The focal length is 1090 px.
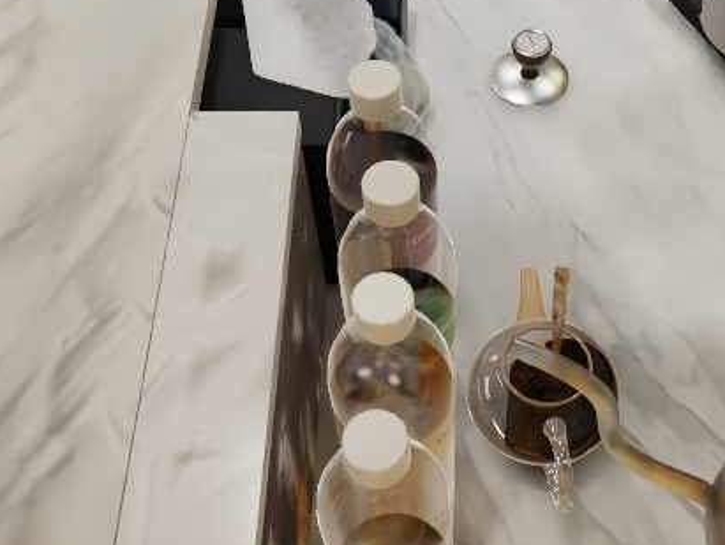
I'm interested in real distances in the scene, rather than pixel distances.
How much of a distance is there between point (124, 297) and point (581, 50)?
1.815 ft

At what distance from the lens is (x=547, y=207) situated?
91.1 centimetres

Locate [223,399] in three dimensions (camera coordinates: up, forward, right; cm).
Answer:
(-6.8, 59.2, -7.4)

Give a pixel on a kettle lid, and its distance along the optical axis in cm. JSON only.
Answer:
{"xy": [526, 62], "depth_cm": 94.6}

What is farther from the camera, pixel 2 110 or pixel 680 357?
pixel 680 357

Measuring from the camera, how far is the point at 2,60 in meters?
0.738

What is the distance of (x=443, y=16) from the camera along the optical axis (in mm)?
1040

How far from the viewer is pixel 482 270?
34.71 inches

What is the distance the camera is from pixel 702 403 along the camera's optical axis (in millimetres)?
806

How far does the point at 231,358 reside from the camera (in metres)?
0.605

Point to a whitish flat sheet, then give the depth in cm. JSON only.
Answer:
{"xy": [328, 25], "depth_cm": 78.9}

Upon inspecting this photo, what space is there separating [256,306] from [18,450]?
0.478 feet

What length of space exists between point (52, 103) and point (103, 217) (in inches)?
4.10

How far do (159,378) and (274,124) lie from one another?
0.610ft

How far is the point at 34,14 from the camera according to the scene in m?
0.760

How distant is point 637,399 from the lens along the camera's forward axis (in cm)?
81.1

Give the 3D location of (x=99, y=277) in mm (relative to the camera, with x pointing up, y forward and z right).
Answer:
(-3, 638, -151)
